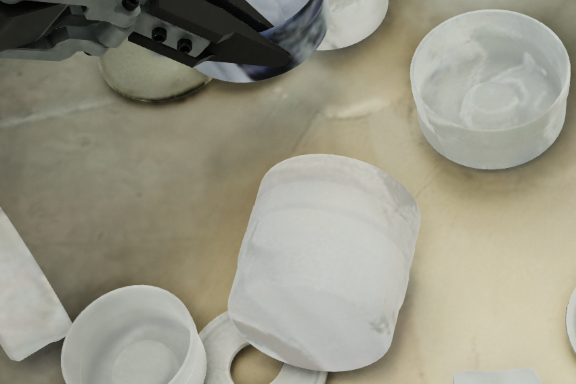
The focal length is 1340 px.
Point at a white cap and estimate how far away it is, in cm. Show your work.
Position in the image: (480, 118)
Edge pixels: (490, 9), (490, 169)
Span in the image = 169 − 9 = 160 px
True span ≈ 6.6 cm
Distance = focal length × true span / span in the image = 1340 × 6.6 / 160 = 55.3 cm
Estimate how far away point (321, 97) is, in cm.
55.6
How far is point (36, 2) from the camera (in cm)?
40.7
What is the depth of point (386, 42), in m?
0.57
